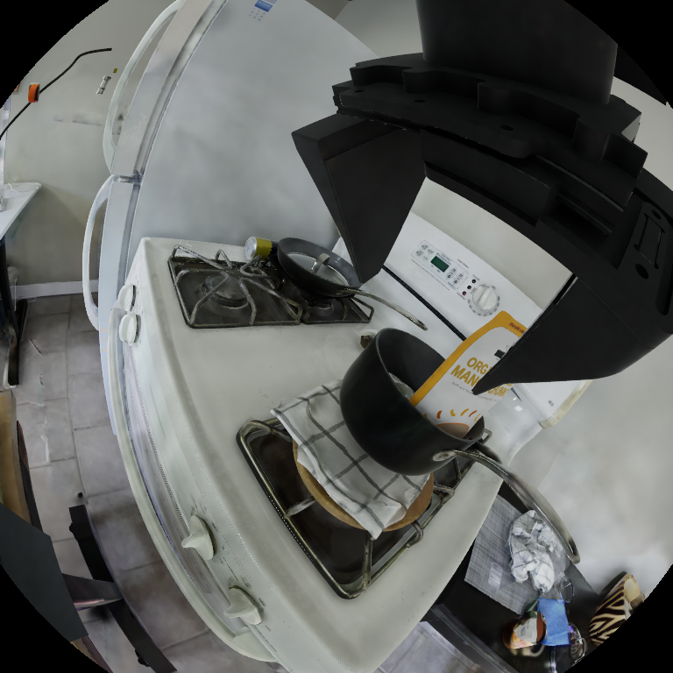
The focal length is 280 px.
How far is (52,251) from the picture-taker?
0.976 m

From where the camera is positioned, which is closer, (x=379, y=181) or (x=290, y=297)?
(x=379, y=181)

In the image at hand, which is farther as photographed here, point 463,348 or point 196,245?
point 196,245

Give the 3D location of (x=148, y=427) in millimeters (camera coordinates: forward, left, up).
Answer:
(333, 277, -134)

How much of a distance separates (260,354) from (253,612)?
33.2cm

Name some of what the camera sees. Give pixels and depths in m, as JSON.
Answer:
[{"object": "wooden round board", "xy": [303, 472], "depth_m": 0.234}, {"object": "grate", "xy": [248, 457], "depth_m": 0.261}, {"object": "black saucepan", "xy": [377, 404], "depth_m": 0.247}, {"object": "freezer door", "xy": [157, 93], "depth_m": 0.295}]

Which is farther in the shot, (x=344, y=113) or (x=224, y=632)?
(x=224, y=632)

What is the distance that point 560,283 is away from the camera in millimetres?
578

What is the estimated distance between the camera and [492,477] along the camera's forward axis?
1.337 feet

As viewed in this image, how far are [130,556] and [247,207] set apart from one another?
1.192 meters

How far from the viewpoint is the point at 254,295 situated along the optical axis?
1.850 feet

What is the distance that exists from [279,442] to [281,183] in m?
0.590

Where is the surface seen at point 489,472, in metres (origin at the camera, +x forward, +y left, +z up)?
(0.422, -0.283, -0.252)

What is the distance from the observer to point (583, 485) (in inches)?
20.33

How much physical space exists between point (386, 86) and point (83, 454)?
4.417ft

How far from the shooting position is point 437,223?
81.1cm

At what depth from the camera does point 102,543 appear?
0.533 metres

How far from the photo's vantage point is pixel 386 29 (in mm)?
767
